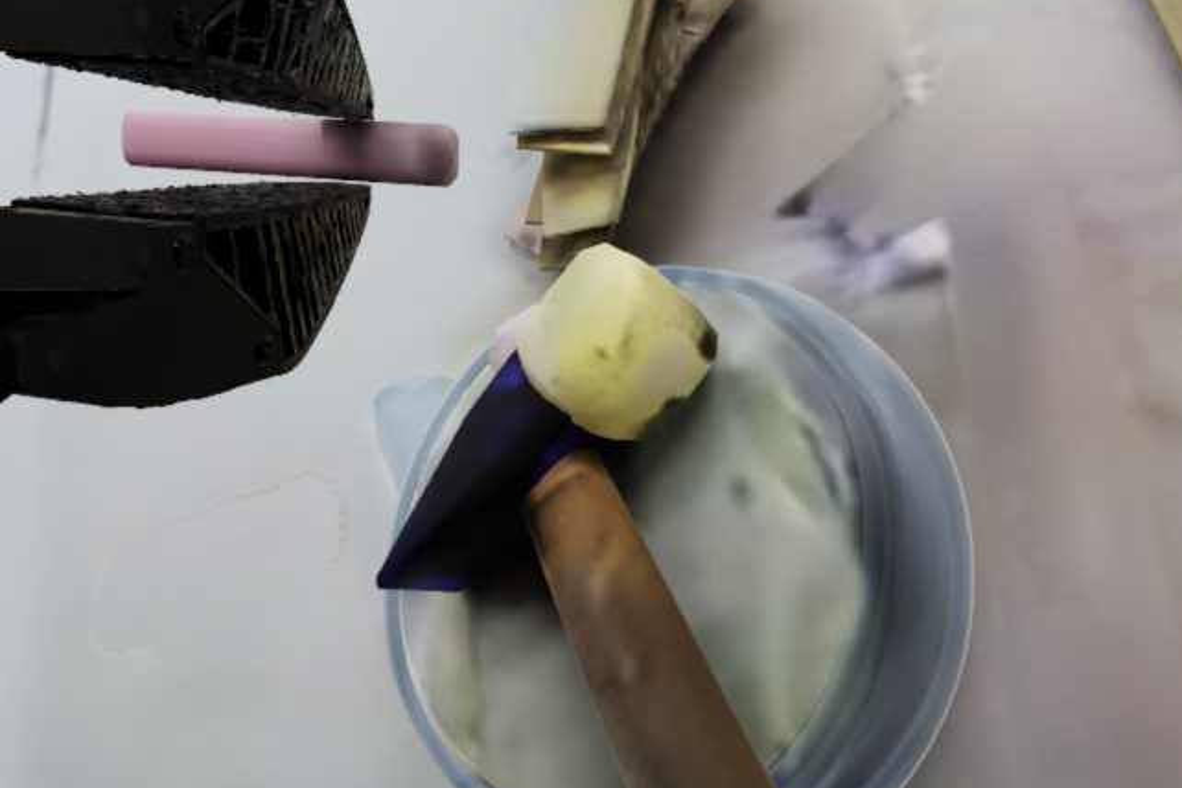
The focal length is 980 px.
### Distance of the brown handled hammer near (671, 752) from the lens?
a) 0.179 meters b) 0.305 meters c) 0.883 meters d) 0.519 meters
a

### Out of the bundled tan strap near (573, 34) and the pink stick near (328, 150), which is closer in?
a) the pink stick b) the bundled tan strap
a

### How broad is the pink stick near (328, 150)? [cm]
1.2 centimeters

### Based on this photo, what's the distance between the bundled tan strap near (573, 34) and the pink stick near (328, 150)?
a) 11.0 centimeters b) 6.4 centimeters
a

